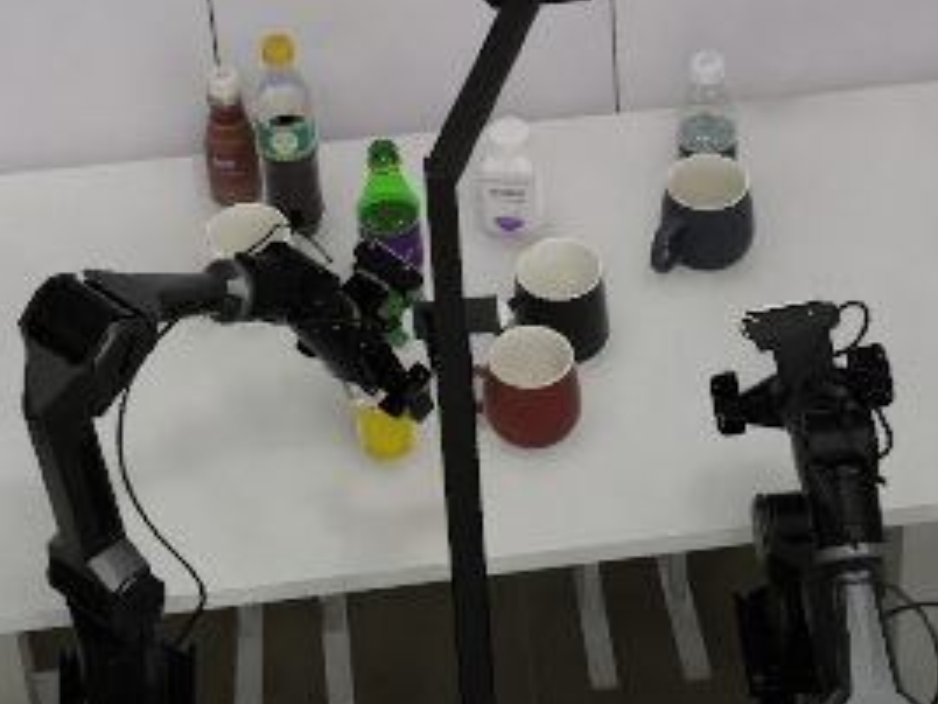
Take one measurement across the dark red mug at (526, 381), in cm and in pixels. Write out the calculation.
Real span ≈ 11.3 cm
Endpoints: (526, 326), (526, 447)
Span in the image = 447 − 326 = 121 px
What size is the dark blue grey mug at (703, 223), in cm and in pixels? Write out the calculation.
Real span ≈ 11.7 cm
Endpoints: (703, 154), (703, 272)
Span in the image = 272 − 154 = 118 px
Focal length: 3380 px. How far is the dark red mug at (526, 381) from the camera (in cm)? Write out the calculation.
Depth = focal length × real span ÷ span in the image = 3380 × 11.3 ÷ 121 = 315.7 cm
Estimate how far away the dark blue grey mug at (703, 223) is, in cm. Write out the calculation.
Depth = focal length × real span ÷ span in the image = 3380 × 11.7 ÷ 118 = 335.1 cm
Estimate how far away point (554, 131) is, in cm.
349.2
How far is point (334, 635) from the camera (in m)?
4.03
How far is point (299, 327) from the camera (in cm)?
295.2
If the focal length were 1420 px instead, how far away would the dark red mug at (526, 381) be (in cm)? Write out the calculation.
Depth = focal length × real span ÷ span in the image = 1420 × 11.3 ÷ 121 = 132.6 cm
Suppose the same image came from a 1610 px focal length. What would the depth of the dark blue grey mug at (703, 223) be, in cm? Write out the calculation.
Depth = focal length × real span ÷ span in the image = 1610 × 11.7 ÷ 118 = 159.6 cm
